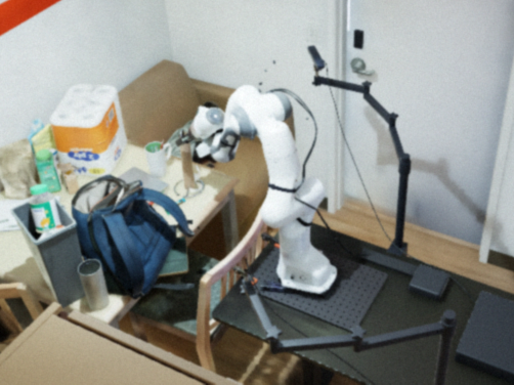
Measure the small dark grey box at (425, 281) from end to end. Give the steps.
Actual span ≈ 12.5 cm
Opposite edges: (412, 277), (445, 288)
Span in pixels = √((445 - 412)² + (288 - 277)²) = 35 px
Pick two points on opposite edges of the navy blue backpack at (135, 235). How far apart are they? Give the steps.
Actual span ≈ 43.0 cm
Opposite edges: (125, 182), (146, 293)
Span in pixels = √((146 - 125)² + (293 - 182)²) = 113 px
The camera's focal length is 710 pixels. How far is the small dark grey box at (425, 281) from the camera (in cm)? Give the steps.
Distance from the camera = focal length · actual span / span in pixels = 710 · 12.5 / 35 = 253.6 cm
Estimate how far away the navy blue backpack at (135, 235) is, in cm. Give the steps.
Distance from the camera = focal length · actual span / span in pixels = 710 · 43.0 / 113 = 270.2 cm
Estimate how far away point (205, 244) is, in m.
3.58
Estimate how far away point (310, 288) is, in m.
2.58
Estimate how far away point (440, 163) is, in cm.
373.9
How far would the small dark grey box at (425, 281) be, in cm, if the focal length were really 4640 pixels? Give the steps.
Distance from the camera = focal length · actual span / span in pixels = 4640 · 12.5 / 35 = 1657.1 cm
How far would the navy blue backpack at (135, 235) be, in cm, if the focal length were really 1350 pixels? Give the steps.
Distance from the camera = focal length · actual span / span in pixels = 1350 · 43.0 / 113 = 513.7 cm
